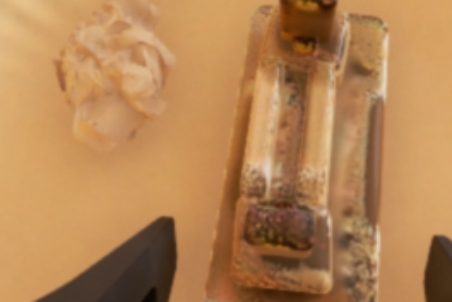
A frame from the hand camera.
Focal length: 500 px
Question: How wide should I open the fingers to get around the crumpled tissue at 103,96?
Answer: Approximately 2.8 centimetres.

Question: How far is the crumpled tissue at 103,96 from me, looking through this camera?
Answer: Approximately 11.8 centimetres.

